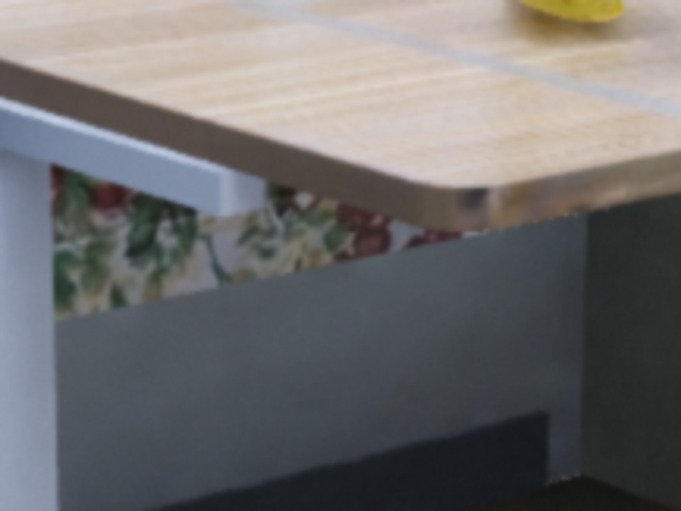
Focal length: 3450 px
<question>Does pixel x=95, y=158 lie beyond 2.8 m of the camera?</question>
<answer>No.</answer>
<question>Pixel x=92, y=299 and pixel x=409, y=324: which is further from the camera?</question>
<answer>pixel x=409, y=324</answer>
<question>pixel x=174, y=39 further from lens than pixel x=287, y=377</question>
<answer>No.</answer>
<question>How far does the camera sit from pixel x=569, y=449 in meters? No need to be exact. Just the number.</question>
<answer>4.0</answer>
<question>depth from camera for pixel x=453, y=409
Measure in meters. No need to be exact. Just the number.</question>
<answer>3.8</answer>
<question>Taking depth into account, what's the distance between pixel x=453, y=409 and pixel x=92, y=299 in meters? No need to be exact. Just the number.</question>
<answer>1.4</answer>
